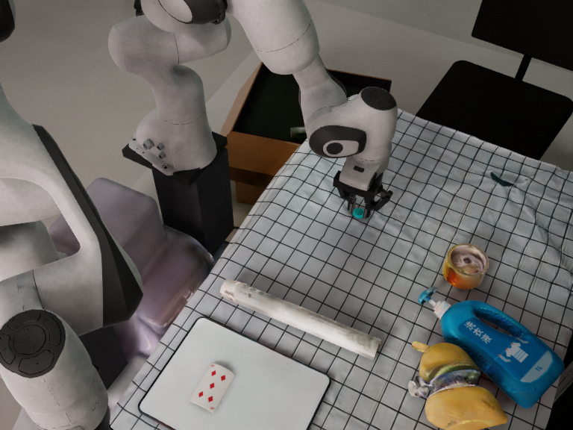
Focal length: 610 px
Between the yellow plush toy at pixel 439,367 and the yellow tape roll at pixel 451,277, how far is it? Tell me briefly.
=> Estimated: 24.5cm.
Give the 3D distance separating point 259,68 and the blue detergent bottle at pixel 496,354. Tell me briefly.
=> ~142.6cm
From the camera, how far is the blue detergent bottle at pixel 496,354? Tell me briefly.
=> Roughly 115.4cm.
